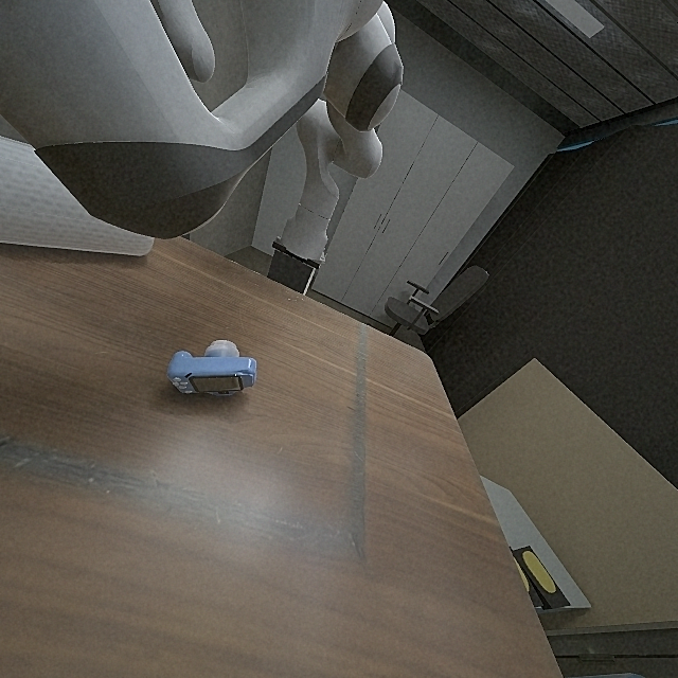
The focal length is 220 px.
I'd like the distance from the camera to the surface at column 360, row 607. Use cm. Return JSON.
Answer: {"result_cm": 18.3}
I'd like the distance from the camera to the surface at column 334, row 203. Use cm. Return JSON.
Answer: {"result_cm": 70.2}
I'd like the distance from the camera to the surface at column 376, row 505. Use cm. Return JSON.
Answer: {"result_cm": 25.0}
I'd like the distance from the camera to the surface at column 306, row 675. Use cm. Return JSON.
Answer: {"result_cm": 14.7}
